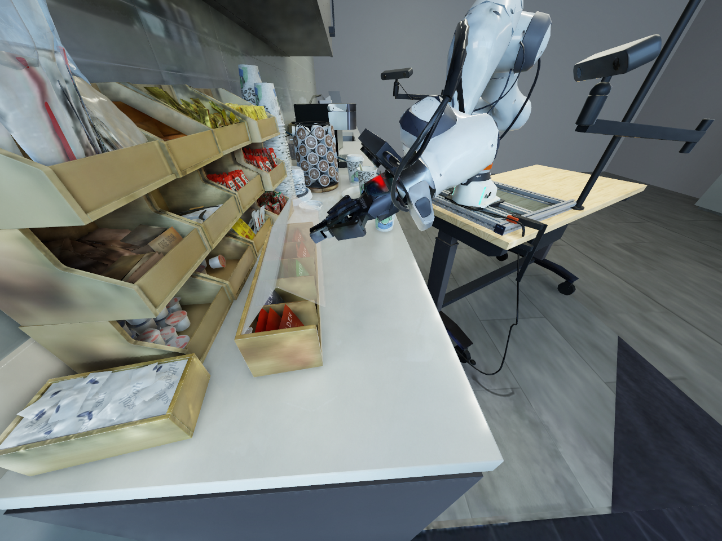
Input: How far does the camera sit from the small wooden bin located at (157,428)? Answer in inches. Roughly is fine.
Output: 11 in.
Input: Which of the coffee pod carousel located at (326,177) and the wooden tea box located at (293,280) is the camera farther from?
Output: The coffee pod carousel.
Input: How far is the wooden tea box located at (293,280) located from the coffee pod carousel located at (326,177)? Answer in inches. Roughly is fine.
Output: 34 in.
Input: Which of the two, the white packet located at (140,378) or the spot at (584,539), is further from the camera?
Output: The spot at (584,539).
Input: How far away does the spot at (236,485) sit from the point where this was shot? Answer in inches. Roughly is fine.
Output: 11 in.
Input: Relative to the camera, is the spot at (656,431) nearer than the spot at (264,119)?
Output: No.
Input: what is distance of the spot at (466,356) to the camera
Answer in inches. Roughly is fine.
Output: 50 in.
